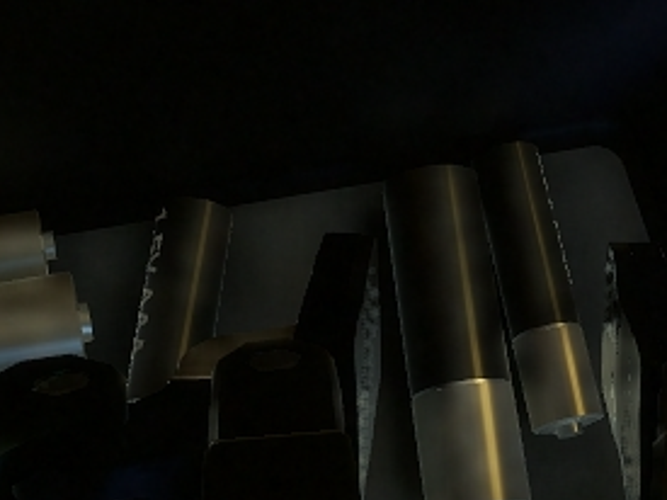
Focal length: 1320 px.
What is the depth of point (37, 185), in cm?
18.0
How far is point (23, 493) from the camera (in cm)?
12.1
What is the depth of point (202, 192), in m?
0.192
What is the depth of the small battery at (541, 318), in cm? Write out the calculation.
Physical size ≈ 4.3 cm
Edge pixels: (501, 146), (570, 436)
Size in the image = √((570 − 501)² + (436 − 146)²) = 298 px
Depth = focal length × physical size ÷ size in the image = 1320 × 4.3 ÷ 298 = 19.0 cm
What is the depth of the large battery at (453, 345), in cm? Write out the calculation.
Physical size ≈ 1.4 cm
Edge pixels: (405, 354), (503, 337)
Size in the image = √((503 − 405)² + (354 − 337)²) = 99 px
Depth = focal length × physical size ÷ size in the image = 1320 × 1.4 ÷ 99 = 18.7 cm
